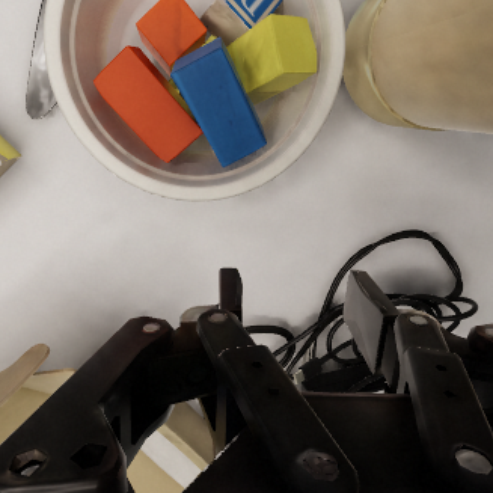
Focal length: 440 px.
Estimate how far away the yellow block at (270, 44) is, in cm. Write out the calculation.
Real span ≈ 4.2 cm
Edges: (259, 21), (292, 87)
Span in the image = √((292 − 259)² + (87 − 21)²) = 74 px
Depth = focal length × real span / span in the image = 440 × 4.2 / 74 = 25.0 cm
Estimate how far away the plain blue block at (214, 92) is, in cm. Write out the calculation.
Real span ≈ 6.3 cm
Edges: (193, 51), (246, 156)
Span in the image = √((246 − 193)² + (156 − 51)²) = 118 px
Depth = focal length × real span / span in the image = 440 × 6.3 / 118 = 23.5 cm
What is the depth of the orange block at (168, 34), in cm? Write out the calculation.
Real span ≈ 3.3 cm
Edges: (149, 50), (194, 13)
Span in the image = √((194 − 149)² + (50 − 13)²) = 58 px
Depth = focal length × real span / span in the image = 440 × 3.3 / 58 = 25.0 cm
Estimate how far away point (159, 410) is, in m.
0.12
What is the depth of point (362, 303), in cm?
15.1
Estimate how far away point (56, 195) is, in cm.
30.3
